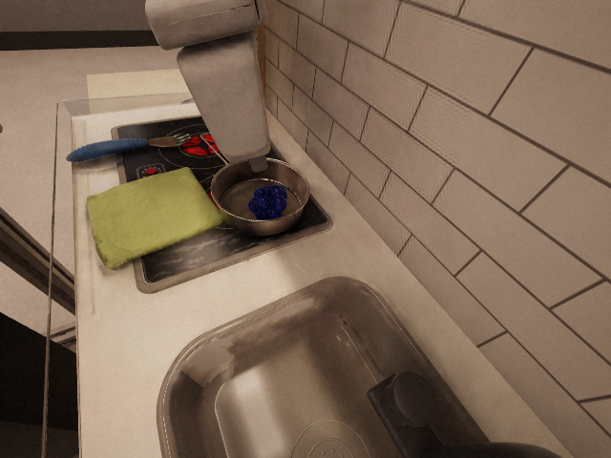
1. Which of pixel column 166, row 81 and the green cloth at column 125, row 220 is the camera farther from? Format: JSON
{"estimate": "pixel column 166, row 81"}
2. What is the true 3D distance from the fork at column 139, row 143 to the green cloth at column 125, row 220? Answer in m. Format: JSON
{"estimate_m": 0.129}
3. I need the depth offset of the fork at column 139, row 143 relative to pixel column 270, row 214, please. Answer in m. Format: JSON
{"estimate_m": 0.073}
4. Tell me how much more distant pixel column 314, row 450 is than pixel column 517, row 93. Answer in m. Format: JSON
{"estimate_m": 0.062}
5. farther from camera: pixel column 12, row 231 than pixel column 347, row 265? Format: JSON
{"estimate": true}
6. Length of the straight line joining pixel column 12, row 231 and pixel column 347, row 265? Answer in m. Format: JSON
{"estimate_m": 0.524}
7. dist pixel column 314, row 450 to pixel column 166, row 81? Answer in m. Format: JSON
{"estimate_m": 2.037}
8. What is the depth value of pixel column 176, row 423? Answer in m. Format: JSON
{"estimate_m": 0.169}
